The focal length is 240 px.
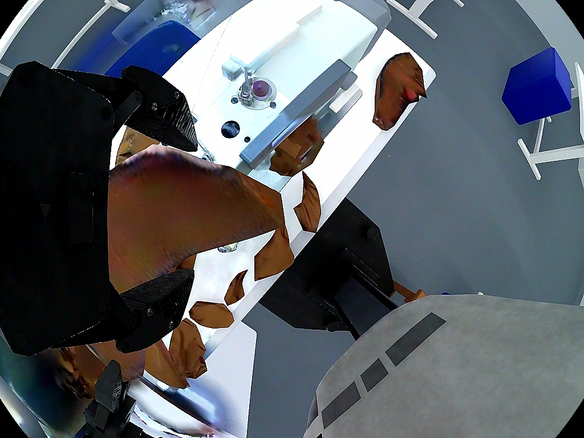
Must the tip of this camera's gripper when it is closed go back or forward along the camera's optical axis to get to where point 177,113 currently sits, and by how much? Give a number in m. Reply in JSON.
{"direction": "back", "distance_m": 0.069}

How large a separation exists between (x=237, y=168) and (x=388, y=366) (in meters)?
0.259

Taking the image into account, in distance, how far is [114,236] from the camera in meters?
0.178

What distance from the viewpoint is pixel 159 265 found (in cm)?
19.4

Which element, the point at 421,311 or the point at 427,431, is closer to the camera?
the point at 427,431

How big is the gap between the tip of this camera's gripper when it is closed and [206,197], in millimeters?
13

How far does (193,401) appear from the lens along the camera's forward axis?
0.535m

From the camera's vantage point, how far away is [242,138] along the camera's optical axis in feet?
0.870

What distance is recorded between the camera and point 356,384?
0.515 ft

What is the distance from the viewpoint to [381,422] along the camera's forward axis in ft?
0.339

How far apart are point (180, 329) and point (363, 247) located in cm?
77.3

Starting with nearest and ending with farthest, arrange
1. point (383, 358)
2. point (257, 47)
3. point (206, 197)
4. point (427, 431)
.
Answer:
point (427, 431), point (383, 358), point (206, 197), point (257, 47)

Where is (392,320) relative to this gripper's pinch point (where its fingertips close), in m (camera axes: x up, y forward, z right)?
(-0.104, 0.003, 0.174)

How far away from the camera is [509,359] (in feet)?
0.234

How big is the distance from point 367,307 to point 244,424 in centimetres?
57.6

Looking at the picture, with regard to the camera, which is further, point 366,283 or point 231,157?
point 366,283

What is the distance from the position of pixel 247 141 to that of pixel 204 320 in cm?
38.4

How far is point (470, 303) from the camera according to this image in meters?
0.143

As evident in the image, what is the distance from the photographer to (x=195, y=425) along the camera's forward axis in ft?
1.442

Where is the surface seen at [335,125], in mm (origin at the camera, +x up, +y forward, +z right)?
(204, 483, 94)

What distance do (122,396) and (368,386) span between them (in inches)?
12.63

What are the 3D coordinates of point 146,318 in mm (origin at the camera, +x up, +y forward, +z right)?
(-53, 101, -77)

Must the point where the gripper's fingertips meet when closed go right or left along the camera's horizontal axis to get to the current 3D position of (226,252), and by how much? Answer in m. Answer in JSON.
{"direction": "left", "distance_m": 0.059}

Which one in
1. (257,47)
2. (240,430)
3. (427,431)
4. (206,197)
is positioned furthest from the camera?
(240,430)

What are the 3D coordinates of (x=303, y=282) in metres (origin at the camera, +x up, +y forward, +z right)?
(-0.266, 0.964, 0.047)

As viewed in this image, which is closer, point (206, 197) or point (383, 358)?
point (383, 358)

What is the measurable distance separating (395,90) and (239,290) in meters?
0.578
